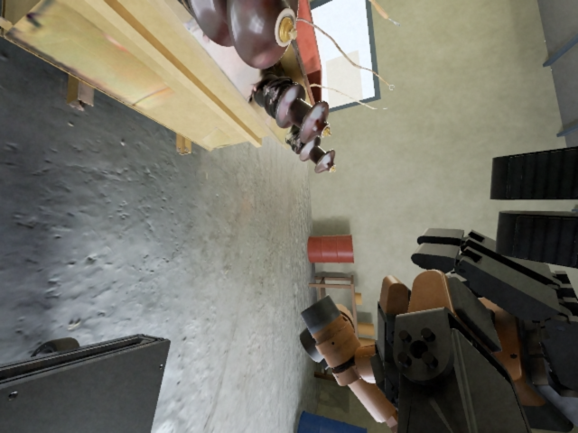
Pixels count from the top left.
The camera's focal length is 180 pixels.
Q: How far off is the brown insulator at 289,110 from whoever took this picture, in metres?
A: About 0.579 metres.
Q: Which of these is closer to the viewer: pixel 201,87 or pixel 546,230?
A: Pixel 546,230.
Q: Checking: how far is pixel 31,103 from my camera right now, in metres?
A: About 0.572 metres.
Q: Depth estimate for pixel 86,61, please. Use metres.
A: About 0.574 metres.
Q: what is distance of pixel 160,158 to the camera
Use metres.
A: About 0.949 metres.
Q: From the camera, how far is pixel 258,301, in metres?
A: About 1.774 metres.
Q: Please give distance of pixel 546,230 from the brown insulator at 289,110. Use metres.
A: About 0.613 metres.
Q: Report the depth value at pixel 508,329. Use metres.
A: About 0.170 metres.
